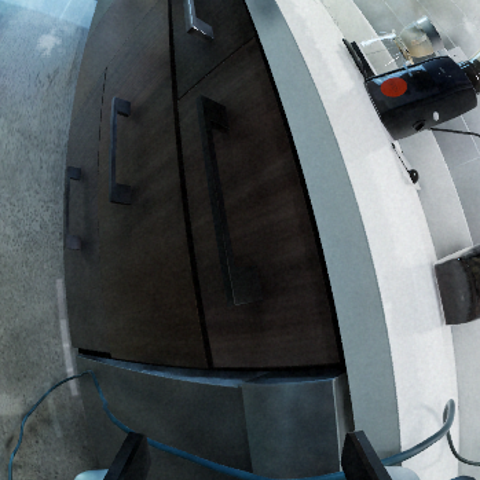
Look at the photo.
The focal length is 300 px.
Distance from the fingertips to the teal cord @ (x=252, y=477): 12.9 centimeters.
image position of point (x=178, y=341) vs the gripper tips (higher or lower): Higher.
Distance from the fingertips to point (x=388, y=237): 21.5 centimeters.
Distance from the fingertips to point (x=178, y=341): 25.4 centimeters.
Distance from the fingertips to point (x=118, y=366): 43.0 centimeters.
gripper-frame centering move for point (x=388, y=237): 13.6 centimeters right, 8.4 centimeters up.
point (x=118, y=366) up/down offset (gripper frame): 15.5 centimeters down.
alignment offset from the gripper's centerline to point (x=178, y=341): 8.3 centimeters left, 5.2 centimeters down.
